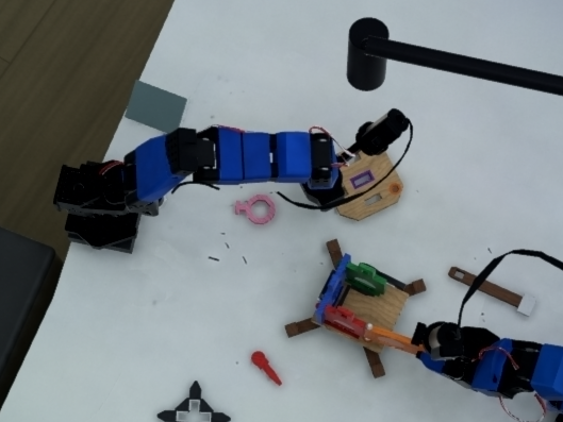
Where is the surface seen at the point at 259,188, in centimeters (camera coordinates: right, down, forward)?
(-2.8, -2.8, 224.1)

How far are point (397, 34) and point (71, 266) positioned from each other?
1.639 ft

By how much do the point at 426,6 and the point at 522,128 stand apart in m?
0.20

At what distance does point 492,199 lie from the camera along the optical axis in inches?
87.65

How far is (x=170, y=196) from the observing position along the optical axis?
224.3 cm

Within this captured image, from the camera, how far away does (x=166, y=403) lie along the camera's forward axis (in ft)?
7.14

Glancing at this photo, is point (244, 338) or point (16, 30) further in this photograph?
point (16, 30)

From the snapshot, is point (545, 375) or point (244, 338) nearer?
point (545, 375)

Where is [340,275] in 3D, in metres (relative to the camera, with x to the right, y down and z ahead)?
(0.068, 0.076, 2.124)

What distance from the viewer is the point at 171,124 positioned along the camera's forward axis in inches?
89.06

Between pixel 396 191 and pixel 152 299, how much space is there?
0.33 m

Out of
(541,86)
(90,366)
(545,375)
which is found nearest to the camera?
(541,86)

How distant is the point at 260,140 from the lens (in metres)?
2.04

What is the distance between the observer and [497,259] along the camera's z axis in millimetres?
1988

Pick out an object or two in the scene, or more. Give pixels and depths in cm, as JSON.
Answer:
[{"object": "star", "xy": [183, 409], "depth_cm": 216.5}, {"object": "door", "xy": [386, 338], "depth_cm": 212.8}, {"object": "green wall", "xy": [354, 271], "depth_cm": 212.9}, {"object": "red wall", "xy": [344, 318], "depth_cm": 210.8}]

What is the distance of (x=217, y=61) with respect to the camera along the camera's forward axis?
2287 millimetres

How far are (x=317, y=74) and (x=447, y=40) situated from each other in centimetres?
16.9

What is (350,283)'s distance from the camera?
217.9 centimetres
